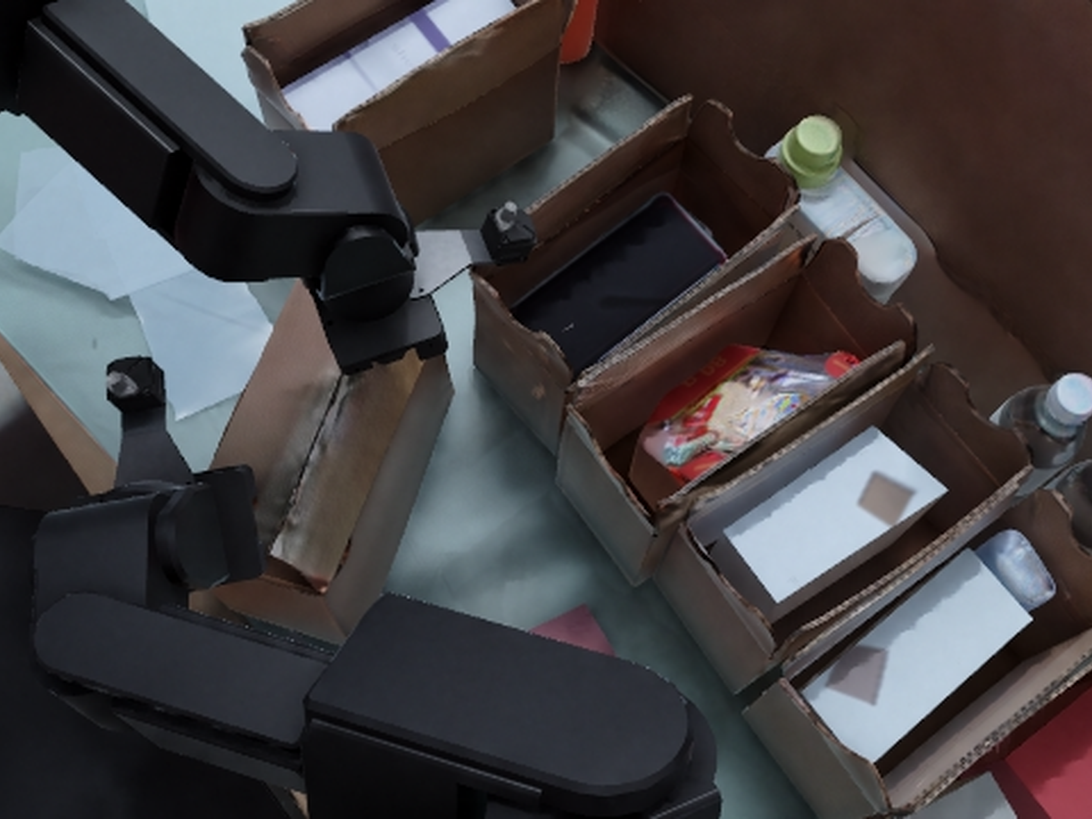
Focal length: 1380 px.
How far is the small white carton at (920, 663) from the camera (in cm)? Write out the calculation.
True size ≈ 6.7 cm
Edge pixels: (880, 618), (948, 695)
Apparent size = √((948 - 880)² + (695 - 618)²) = 103 px
Depth = focal length × true size / apparent size = 1380 × 6.7 / 103 = 89.8 cm
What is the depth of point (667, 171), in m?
1.082
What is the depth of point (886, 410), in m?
1.053
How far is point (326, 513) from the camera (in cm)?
88.7
